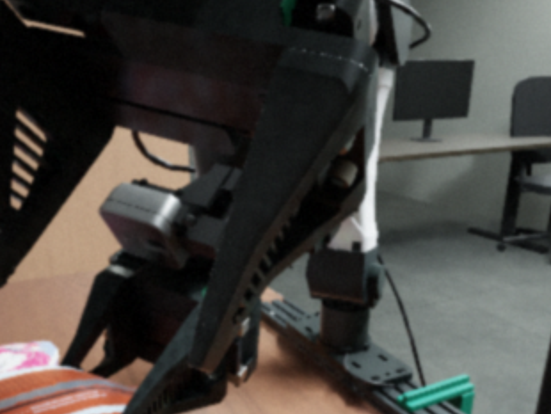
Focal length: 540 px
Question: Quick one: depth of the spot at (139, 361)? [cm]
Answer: 70 cm

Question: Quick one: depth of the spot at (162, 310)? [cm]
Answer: 31 cm

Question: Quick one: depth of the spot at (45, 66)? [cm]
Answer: 17 cm

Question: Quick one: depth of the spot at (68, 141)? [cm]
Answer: 18 cm

